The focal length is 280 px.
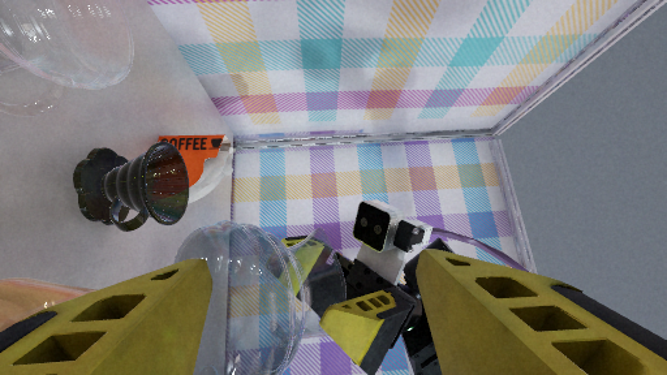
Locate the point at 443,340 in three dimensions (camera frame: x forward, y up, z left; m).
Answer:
(0.079, -0.044, -0.031)

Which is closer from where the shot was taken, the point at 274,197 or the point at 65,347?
the point at 65,347

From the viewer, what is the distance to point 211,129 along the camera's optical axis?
732 mm

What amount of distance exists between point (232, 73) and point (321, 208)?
479mm

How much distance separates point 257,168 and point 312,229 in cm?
28.7

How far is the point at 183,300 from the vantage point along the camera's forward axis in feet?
0.245

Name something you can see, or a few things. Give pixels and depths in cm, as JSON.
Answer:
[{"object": "dark green dripper", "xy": [151, 172], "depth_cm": 37.9}]

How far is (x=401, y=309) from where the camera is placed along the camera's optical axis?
0.207m

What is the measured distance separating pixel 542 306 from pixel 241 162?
0.989 m

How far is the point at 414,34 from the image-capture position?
1.908 feet

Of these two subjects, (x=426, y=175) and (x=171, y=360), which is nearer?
(x=171, y=360)

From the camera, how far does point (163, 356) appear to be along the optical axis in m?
0.065

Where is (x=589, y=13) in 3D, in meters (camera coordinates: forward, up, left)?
(0.555, 0.346, -0.510)

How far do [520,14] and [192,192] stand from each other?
700 mm

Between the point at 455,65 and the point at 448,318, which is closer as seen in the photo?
the point at 448,318

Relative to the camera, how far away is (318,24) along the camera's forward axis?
0.545 metres

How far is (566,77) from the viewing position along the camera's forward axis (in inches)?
28.25

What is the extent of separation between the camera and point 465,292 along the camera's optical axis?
0.218 feet
